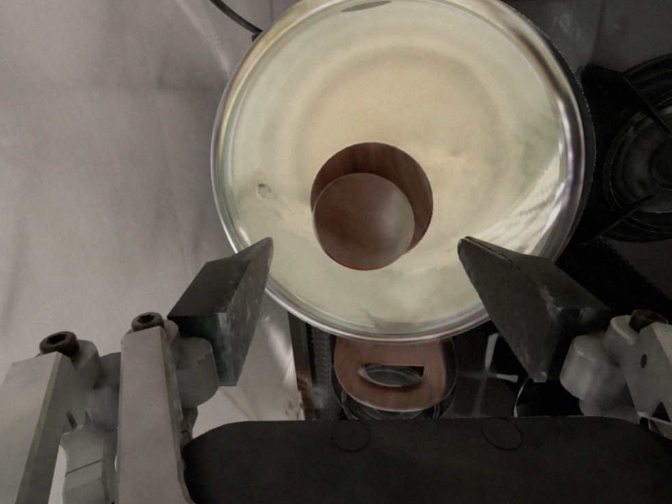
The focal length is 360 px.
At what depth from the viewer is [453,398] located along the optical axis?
1.367ft

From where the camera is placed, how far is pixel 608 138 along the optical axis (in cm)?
28.2

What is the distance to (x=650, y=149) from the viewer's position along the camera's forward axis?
0.265 m

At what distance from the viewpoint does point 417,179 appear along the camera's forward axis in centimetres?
17.3

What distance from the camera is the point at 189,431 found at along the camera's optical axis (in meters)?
0.067

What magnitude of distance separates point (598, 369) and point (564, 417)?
3.0 centimetres

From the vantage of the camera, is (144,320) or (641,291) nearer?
(144,320)

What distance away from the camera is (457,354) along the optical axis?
398mm

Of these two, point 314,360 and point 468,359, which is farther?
point 314,360

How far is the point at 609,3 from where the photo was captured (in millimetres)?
257

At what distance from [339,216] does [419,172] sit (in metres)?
0.048

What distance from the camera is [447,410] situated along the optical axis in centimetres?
42.6

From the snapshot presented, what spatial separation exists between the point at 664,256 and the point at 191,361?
1.327 feet

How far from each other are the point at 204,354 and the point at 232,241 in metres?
0.169

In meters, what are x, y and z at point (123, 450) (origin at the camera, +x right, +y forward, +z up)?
(-0.022, 0.037, -0.021)

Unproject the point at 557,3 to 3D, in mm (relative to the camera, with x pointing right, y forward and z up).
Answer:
(164, 263, 184)

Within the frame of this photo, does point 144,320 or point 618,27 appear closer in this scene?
point 144,320
